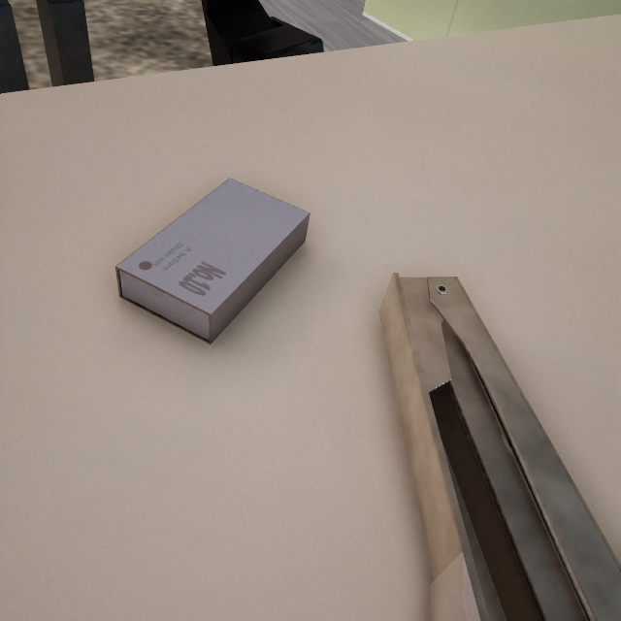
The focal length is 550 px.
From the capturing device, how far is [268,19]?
0.803 m

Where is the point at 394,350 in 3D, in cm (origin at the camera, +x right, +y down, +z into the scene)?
(2.1, 1.0, 13.9)

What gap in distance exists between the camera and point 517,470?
0.365 ft

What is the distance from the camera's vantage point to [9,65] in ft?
2.516

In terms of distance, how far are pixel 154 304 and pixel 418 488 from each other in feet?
0.257

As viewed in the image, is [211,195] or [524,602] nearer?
[524,602]

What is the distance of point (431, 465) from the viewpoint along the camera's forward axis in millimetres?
111

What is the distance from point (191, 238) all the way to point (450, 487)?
9.2 cm

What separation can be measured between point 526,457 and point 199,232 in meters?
0.100

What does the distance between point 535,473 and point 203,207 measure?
0.111m

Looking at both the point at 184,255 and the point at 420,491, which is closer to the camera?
the point at 420,491

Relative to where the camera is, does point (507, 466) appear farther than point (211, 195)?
No

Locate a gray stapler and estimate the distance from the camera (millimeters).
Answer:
(544,528), 103 millimeters

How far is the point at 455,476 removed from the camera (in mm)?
120

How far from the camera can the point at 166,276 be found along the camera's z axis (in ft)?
0.458

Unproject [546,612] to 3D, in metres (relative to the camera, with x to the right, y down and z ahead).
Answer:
(0.040, 0.051, 0.093)

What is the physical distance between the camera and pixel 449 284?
14.4 centimetres

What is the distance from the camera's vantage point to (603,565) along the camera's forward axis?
98 millimetres
